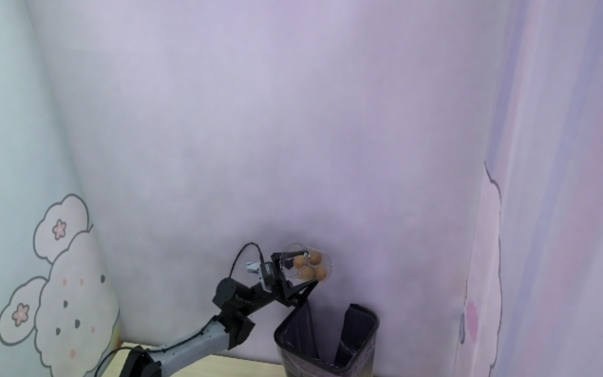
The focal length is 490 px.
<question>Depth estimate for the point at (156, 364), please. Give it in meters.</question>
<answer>about 1.006 meters</answer>
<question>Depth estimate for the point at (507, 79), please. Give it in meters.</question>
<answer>about 0.872 meters</answer>
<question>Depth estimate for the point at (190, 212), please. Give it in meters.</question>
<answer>about 1.252 meters</answer>
